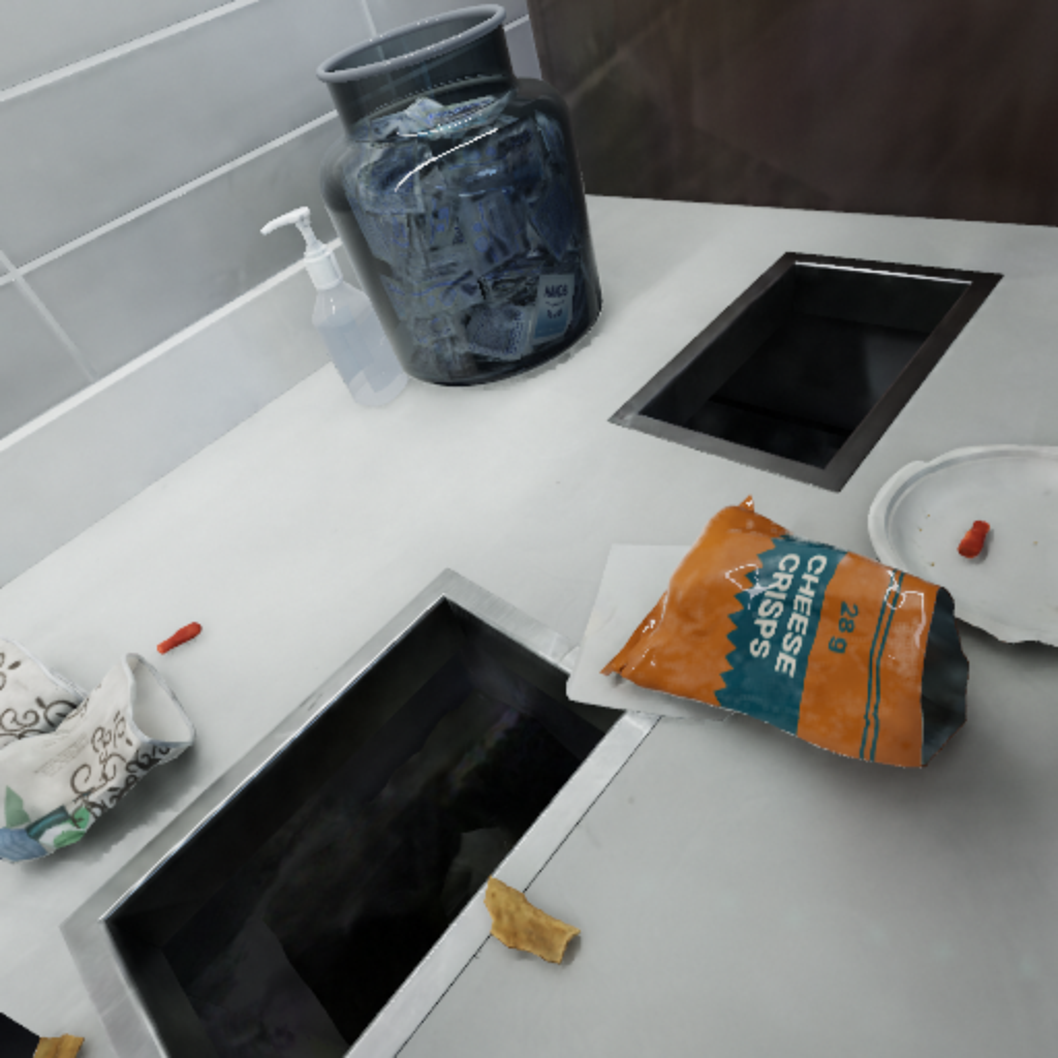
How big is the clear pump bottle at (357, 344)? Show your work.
True size: about 11.6 cm
Edges: (327, 283), (386, 402)
Size in the image = sqrt((386 - 327)^2 + (402 - 283)^2) = 133 px
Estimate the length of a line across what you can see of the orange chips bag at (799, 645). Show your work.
True size: about 8.7 cm
Edges: (773, 725), (833, 545)
Size in the image = sqrt((833 - 773)^2 + (725 - 545)^2) = 190 px
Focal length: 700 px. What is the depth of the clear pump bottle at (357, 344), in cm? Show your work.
Depth = focal length * true size / size in the image = 700 * 11.6 / 133 = 61.1 cm
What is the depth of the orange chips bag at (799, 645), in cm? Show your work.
Depth = focal length * true size / size in the image = 700 * 8.7 / 190 = 32.1 cm
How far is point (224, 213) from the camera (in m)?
0.649
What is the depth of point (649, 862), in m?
0.320
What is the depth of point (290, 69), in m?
0.647
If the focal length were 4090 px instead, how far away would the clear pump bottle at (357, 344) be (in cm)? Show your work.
Depth = focal length * true size / size in the image = 4090 * 11.6 / 133 = 356.7 cm
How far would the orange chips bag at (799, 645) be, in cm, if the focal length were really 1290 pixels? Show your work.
Depth = focal length * true size / size in the image = 1290 * 8.7 / 190 = 59.1 cm
